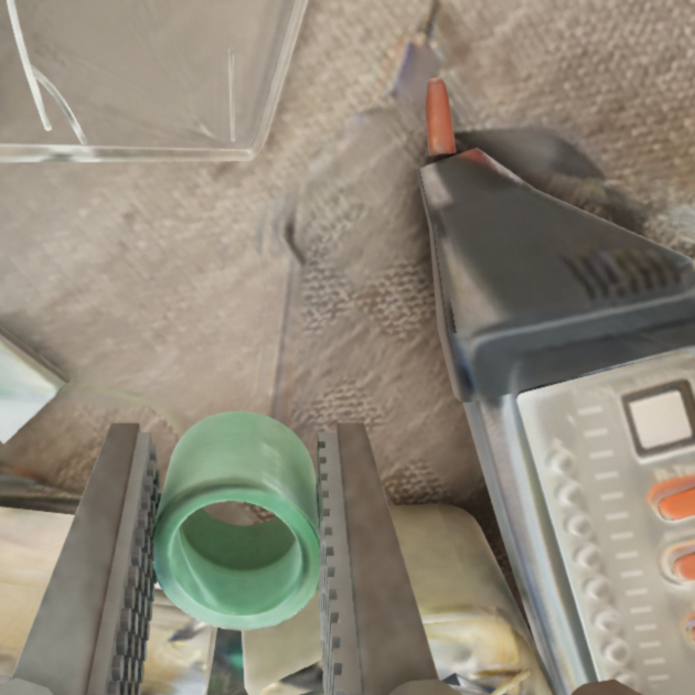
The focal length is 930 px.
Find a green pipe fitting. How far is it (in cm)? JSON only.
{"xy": [266, 453], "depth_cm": 15.6}
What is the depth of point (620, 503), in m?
0.182
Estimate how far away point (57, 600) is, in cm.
12.1
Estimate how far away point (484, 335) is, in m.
0.183
